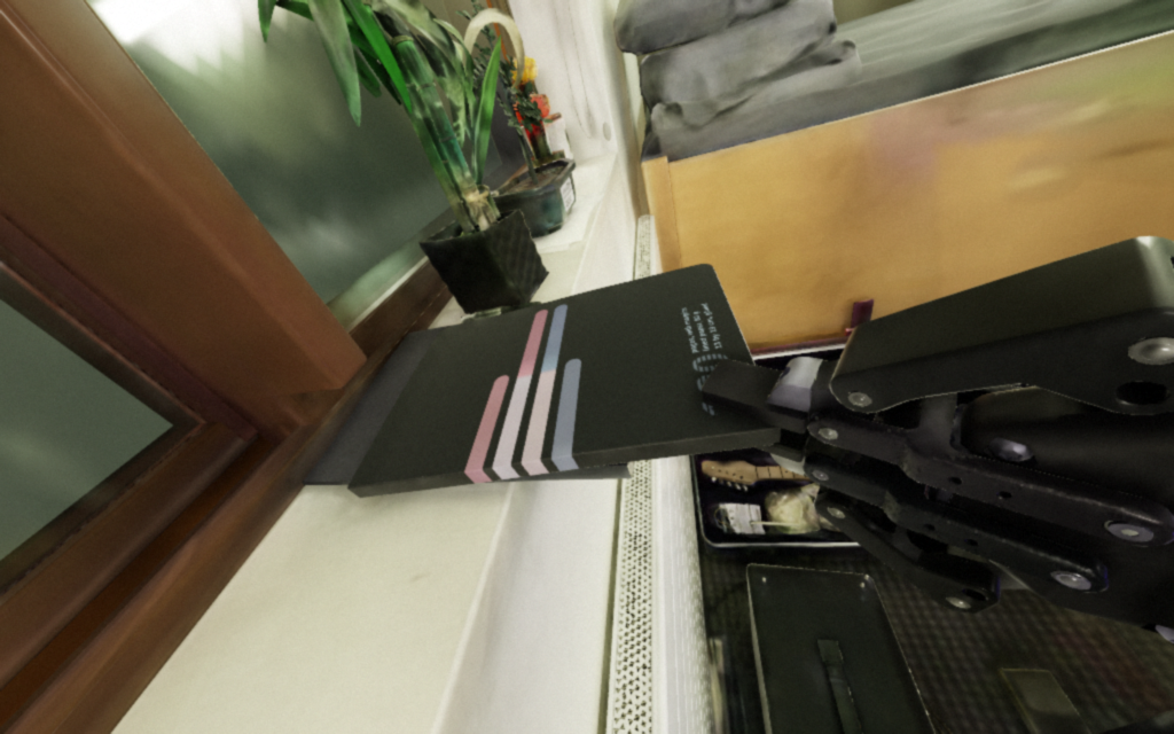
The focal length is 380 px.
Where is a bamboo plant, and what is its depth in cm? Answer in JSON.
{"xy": [474, 270], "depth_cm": 31.4}
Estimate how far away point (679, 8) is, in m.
0.886
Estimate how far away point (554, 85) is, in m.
0.711
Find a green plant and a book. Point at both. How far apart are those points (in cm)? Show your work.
Green plant: at (550, 207), depth ≈ 43.4 cm
Book: at (632, 350), depth ≈ 19.2 cm
Gap in the image plane ≈ 18.6 cm
Depth gap = 43.4 - 19.2 = 24.2 cm
Distance = √(gap in the image plane² + depth gap²) = √(18.6² + 24.2²) = 30.5 cm
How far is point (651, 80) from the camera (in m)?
0.997
